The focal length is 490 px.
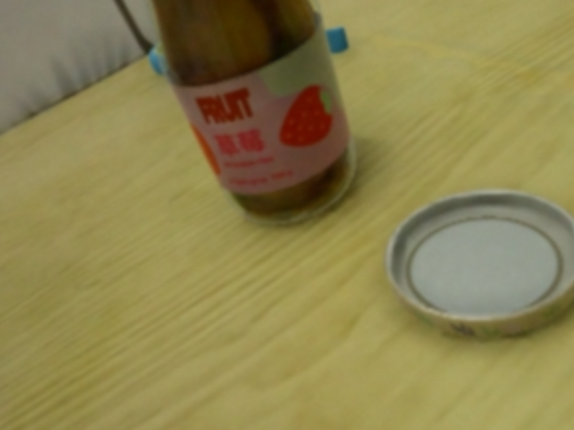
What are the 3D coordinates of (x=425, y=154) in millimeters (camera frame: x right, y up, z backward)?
(61, 26, -218)

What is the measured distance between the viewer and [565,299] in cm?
13.0

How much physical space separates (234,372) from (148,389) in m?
0.032

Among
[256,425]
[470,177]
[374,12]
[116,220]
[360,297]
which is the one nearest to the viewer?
[256,425]

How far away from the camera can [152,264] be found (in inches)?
8.63

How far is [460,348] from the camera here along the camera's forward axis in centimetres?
13.5

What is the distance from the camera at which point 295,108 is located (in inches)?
7.01

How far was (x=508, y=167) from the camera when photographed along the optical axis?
0.193 m

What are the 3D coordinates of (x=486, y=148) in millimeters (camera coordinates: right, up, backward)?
(84, 27, -207)

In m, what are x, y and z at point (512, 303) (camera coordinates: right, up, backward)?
(0.066, -0.026, -0.139)

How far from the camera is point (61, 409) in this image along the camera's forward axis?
166 millimetres

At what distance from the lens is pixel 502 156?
0.200 m

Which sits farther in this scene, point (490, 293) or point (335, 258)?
point (335, 258)

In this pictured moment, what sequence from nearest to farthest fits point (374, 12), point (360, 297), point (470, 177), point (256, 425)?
1. point (256, 425)
2. point (360, 297)
3. point (470, 177)
4. point (374, 12)

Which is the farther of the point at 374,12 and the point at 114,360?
the point at 374,12

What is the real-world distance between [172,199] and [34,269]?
77 mm

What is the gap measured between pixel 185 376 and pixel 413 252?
8.9 cm

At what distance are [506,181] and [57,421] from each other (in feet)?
0.603

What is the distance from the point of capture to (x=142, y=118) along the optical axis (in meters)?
0.371

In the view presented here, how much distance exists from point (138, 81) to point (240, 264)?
0.304 meters

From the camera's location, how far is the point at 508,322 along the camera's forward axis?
12.8cm

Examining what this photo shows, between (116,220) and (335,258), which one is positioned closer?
(335,258)

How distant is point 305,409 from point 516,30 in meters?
0.251
